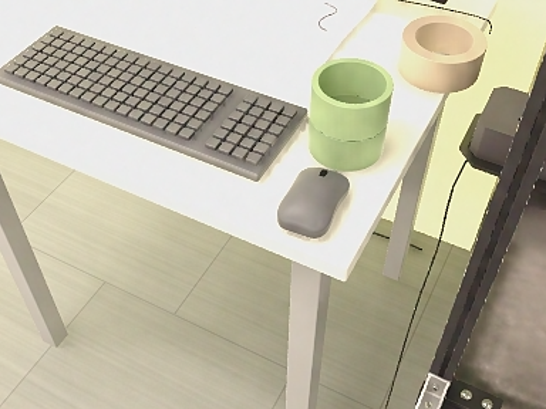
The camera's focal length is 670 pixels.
(1) please estimate depth for the keyboard seen at (245, 117)
Solution: Around 84.9 cm
(2) whats closer to the camera pixel (448, 307) or the computer mouse seen at (326, 195)
Solution: The computer mouse seen at (326, 195)
(3) Are the camera and pixel (231, 259) less than 390 cm apart?
Solution: Yes
(4) Which is the more faraway one, pixel (250, 44) or pixel (242, 315)?
Solution: Pixel (242, 315)
(5) For this image, determine the depth of pixel (209, 408).
Solution: Around 138.3 cm
(6) Depth of pixel (299, 236) from the viewer?
Solution: Around 74.7 cm
(7) Tell me the distance from the camera to pixel (144, 12).
Solution: Around 105.0 cm
